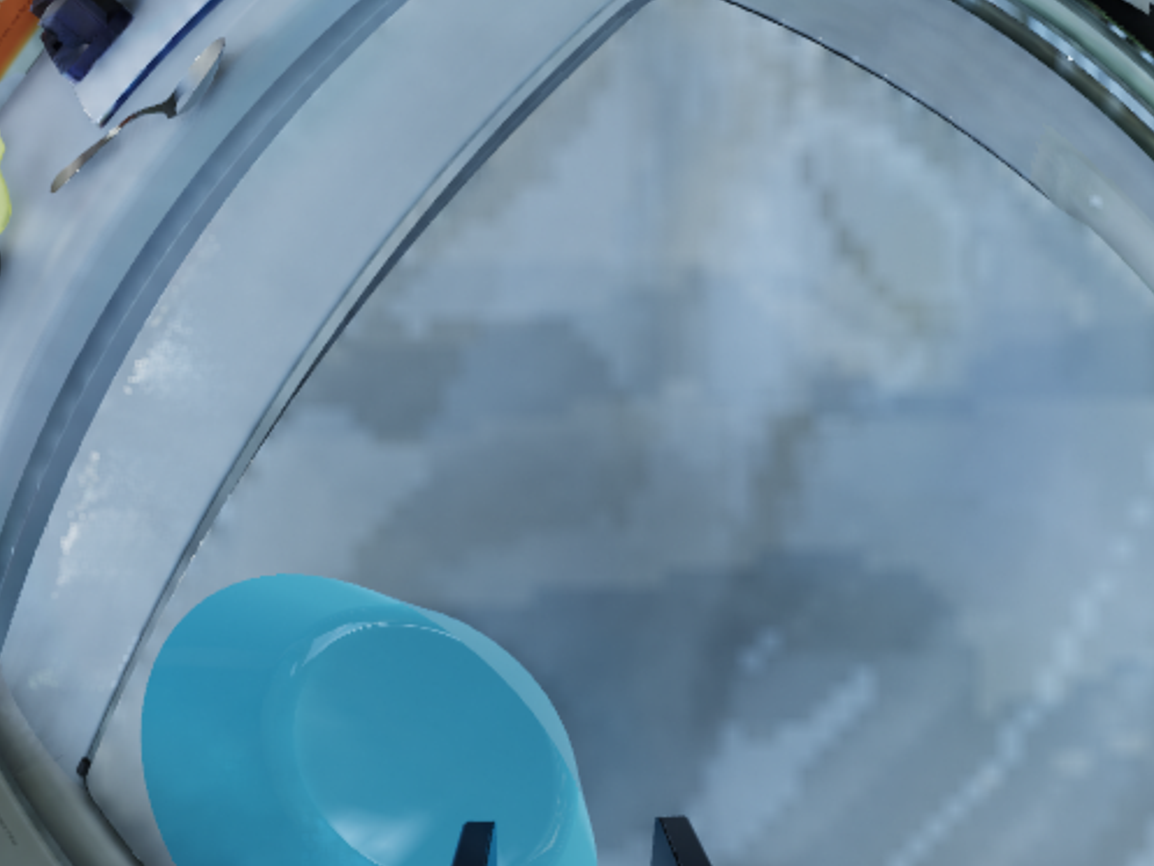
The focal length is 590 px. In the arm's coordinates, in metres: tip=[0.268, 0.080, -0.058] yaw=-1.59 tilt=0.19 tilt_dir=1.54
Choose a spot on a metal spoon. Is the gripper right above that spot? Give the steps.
Metal spoon: pixel (191, 80)
Spot straight below the gripper: (583, 825)
Error right in the picture ~ -0.190 m
Error up in the picture ~ 0.280 m
Picture right, in the arm's axes = (cos(yaw), sin(yaw)) = (cos(-1.59), sin(-1.59)) = (-0.019, -1.000)
Picture up, in the arm's axes = (-sin(yaw), cos(yaw)) = (1.000, -0.019)
Move = error right * picture right + error up * picture up = -0.190 * (-0.019, -1.000) + 0.280 * (1.000, -0.019) = (0.284, 0.185) m
Goal = tip + move = (0.268, 0.080) + (0.284, 0.185) = (0.552, 0.265) m
Length of the move = sqrt(0.284**2 + 0.185**2) = 0.339 m
Lined up (within 0.02 m)? 0.339 >= 0.02, so no
